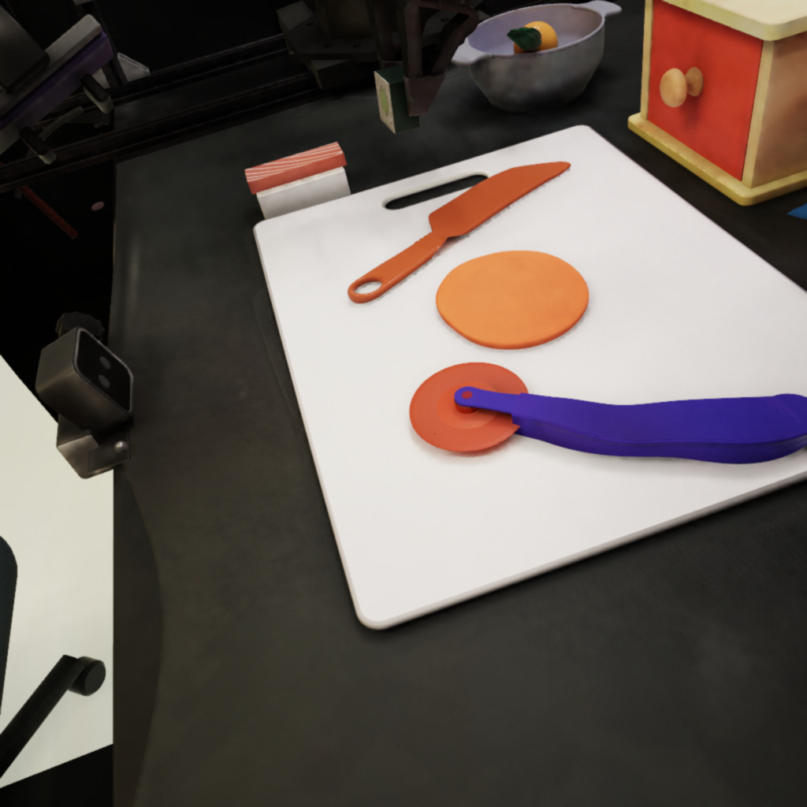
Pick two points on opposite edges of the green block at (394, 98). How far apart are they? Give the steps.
True size ≈ 4.9 cm
Edges: (387, 67), (403, 131)
Apparent size = sqrt((403 - 387)^2 + (131 - 67)^2) = 66 px
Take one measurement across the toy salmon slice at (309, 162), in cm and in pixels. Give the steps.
True size ≈ 7.7 cm
Edges: (247, 182), (343, 152)
Apparent size = sqrt((343 - 247)^2 + (182 - 152)^2) = 101 px
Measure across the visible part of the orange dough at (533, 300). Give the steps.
True size ≈ 8.7 cm
Edges: (436, 300), (588, 300)
Apparent size = 588 - 436 = 152 px
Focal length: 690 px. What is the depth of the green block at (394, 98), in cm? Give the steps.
Depth = focal length * true size / apparent size = 690 * 4.9 / 66 = 51.2 cm
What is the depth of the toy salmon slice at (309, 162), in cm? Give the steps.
Depth = focal length * true size / apparent size = 690 * 7.7 / 101 = 52.6 cm
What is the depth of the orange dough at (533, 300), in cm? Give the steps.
Depth = focal length * true size / apparent size = 690 * 8.7 / 152 = 39.5 cm
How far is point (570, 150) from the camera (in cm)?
52.6
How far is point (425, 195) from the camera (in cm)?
52.8
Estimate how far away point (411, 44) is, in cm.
45.8
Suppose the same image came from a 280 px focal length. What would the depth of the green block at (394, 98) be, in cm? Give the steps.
Depth = focal length * true size / apparent size = 280 * 4.9 / 66 = 20.8 cm
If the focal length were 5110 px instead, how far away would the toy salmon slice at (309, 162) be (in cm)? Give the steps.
Depth = focal length * true size / apparent size = 5110 * 7.7 / 101 = 389.6 cm
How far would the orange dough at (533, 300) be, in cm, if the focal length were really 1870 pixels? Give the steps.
Depth = focal length * true size / apparent size = 1870 * 8.7 / 152 = 107.0 cm
